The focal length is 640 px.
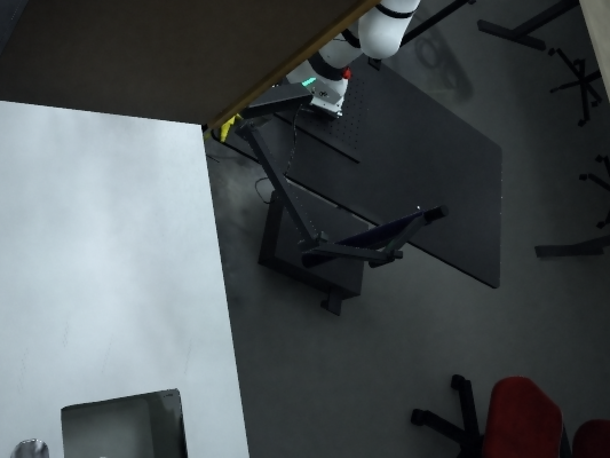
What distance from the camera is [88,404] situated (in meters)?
1.383

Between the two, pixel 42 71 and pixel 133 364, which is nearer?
pixel 42 71

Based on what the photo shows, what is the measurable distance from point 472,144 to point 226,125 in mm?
1118

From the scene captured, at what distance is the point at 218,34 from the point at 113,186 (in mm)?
757

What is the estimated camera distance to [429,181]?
7.177ft

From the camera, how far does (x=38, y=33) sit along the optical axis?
68.8cm

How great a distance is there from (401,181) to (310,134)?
0.386 meters

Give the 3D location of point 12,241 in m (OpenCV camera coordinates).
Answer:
(-0.584, 0.024, 1.255)

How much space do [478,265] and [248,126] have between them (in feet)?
4.234

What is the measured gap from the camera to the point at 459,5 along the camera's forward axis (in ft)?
6.227

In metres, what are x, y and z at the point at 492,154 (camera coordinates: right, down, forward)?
(0.724, -0.289, 2.479)

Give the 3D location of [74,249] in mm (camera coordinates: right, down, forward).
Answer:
(-484, 42, 1330)

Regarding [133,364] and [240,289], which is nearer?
[133,364]

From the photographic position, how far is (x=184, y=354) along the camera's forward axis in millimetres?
1419

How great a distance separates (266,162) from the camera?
3.982 feet

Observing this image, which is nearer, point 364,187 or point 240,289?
point 364,187

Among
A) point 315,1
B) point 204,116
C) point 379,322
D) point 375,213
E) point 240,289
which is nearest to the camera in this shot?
point 315,1

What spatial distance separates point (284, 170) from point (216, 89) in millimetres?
898

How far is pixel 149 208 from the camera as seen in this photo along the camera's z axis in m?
1.465

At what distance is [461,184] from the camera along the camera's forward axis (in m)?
2.298

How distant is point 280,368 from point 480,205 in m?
1.033

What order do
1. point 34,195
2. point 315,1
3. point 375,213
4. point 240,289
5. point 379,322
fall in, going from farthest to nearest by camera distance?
point 379,322 → point 240,289 → point 375,213 → point 34,195 → point 315,1

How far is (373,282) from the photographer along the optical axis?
310.6 centimetres
